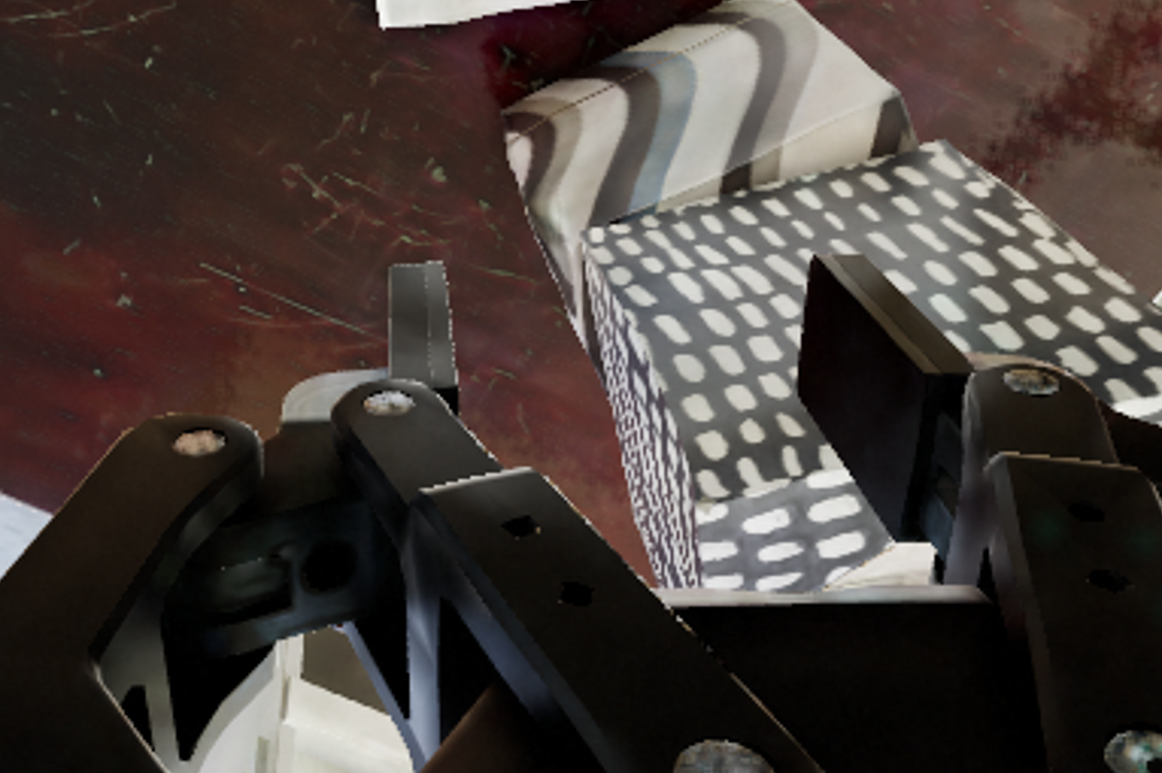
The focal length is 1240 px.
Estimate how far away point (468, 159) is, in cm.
49.4
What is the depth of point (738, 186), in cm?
35.9
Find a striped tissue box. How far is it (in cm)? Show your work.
Pixel: (678, 131)
Edges: (545, 257), (890, 84)
Size in pixels = √((890 − 545)² + (257 − 84)²) = 386 px
Actual size ≈ 11.1 cm
Depth = focal length × actual size ÷ size in pixels = 1240 × 11.1 ÷ 386 = 35.7 cm
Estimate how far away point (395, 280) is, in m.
0.157
